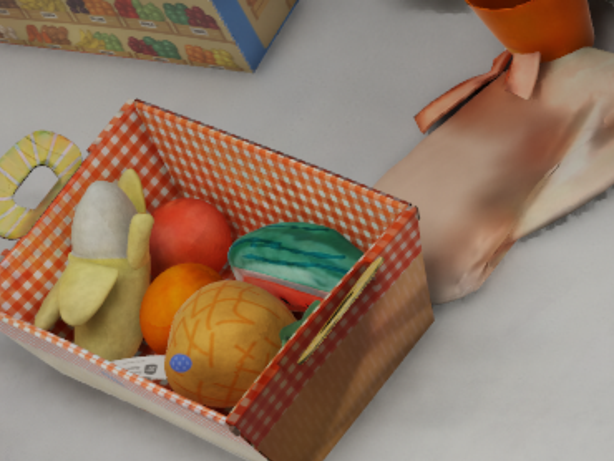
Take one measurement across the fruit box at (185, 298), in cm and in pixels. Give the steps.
Actual size ≈ 18.1 cm
Endpoints: (135, 406), (259, 144)
Size in the image = √((259 − 135)² + (406 − 144)²) = 290 px
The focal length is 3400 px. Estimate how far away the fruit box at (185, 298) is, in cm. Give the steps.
Distance from the camera = focal length × actual size ÷ size in the image = 3400 × 18.1 ÷ 290 = 212.2 cm
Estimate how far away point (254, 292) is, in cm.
209.4
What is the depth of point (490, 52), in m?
2.237
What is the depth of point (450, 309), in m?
2.110
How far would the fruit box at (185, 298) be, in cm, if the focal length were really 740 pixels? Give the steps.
Distance from the camera = focal length × actual size ÷ size in the image = 740 × 18.1 ÷ 290 = 46.2 cm
